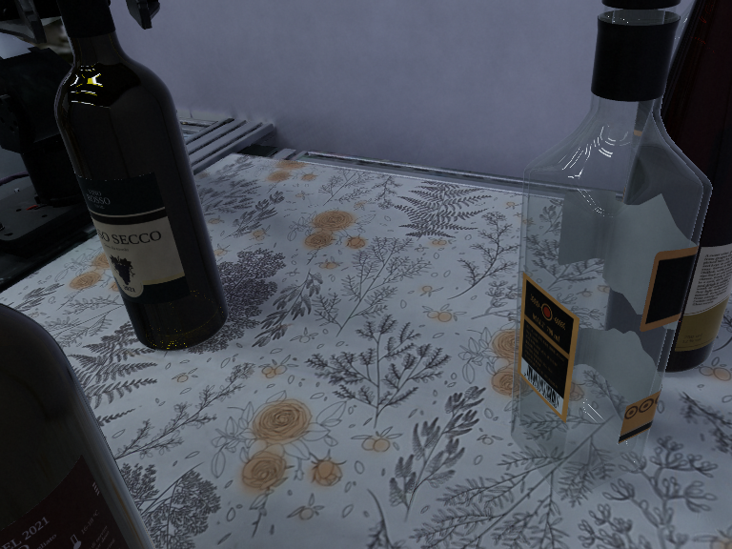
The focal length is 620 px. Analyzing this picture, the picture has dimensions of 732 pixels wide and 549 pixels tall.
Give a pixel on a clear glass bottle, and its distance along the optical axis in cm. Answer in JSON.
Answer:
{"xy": [626, 236], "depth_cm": 24.9}

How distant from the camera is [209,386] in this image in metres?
0.455

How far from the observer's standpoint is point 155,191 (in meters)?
0.419

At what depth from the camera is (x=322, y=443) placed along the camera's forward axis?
1.311ft

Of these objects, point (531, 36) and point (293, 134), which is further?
point (293, 134)

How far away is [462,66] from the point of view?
2.410ft

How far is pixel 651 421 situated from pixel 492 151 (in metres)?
0.502

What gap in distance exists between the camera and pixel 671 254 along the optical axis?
26.5 cm

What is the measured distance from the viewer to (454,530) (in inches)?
13.34

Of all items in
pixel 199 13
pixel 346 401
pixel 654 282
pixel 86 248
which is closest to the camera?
pixel 654 282

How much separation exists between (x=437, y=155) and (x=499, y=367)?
0.436 metres

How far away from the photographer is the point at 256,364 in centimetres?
47.0

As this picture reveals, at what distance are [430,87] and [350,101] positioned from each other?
12.2 centimetres

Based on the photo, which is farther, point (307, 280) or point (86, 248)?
point (86, 248)

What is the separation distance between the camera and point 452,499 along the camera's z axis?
35.5 centimetres

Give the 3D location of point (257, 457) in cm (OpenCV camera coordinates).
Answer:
(-6.8, 11.7, 39.5)

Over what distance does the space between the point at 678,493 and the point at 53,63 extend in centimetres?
65.3

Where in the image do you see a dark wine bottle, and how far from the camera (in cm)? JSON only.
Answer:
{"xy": [152, 173], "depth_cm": 41.2}

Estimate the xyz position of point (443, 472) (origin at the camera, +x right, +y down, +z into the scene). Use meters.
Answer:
(0.047, 0.120, 0.372)
